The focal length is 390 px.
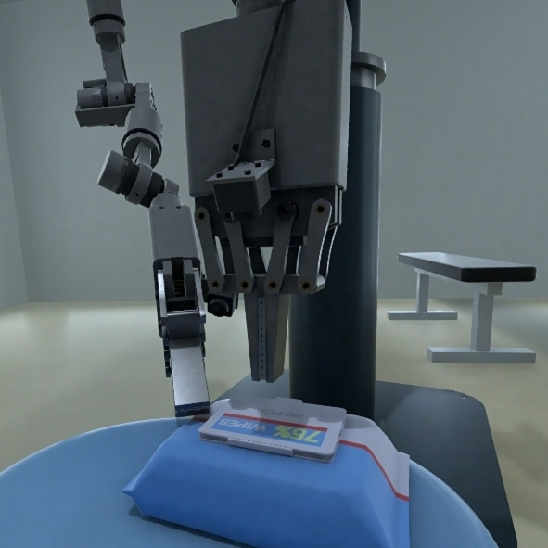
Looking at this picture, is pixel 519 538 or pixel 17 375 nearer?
pixel 519 538

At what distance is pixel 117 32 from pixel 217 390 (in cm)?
121.5

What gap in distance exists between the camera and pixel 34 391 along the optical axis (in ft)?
4.99

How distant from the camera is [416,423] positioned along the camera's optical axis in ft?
2.41

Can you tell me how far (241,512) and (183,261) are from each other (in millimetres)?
196

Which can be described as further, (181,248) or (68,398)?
(68,398)

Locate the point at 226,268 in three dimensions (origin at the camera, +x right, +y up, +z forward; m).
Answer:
(-0.034, 0.003, 0.275)

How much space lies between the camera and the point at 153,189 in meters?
0.49

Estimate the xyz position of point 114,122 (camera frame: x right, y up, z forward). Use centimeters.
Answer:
(-27.4, 25.7, 67.5)

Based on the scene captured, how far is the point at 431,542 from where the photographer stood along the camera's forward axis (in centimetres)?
20.3

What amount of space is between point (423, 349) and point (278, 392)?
1398 mm

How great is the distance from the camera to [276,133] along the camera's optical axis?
0.23 metres

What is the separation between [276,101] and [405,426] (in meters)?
0.67

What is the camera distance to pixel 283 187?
22.9 centimetres

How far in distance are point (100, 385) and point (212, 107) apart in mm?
1625

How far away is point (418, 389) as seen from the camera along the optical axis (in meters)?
0.89

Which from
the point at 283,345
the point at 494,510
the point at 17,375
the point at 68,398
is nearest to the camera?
the point at 283,345

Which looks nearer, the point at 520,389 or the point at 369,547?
the point at 369,547

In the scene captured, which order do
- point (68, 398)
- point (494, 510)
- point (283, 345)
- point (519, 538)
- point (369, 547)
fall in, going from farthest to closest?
point (68, 398) > point (519, 538) > point (494, 510) > point (283, 345) > point (369, 547)

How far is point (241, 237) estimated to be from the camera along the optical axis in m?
0.24

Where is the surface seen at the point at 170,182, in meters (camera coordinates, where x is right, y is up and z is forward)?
(-0.135, 0.117, 0.507)

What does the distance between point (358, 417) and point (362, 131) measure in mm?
465

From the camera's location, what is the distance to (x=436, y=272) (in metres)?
2.03
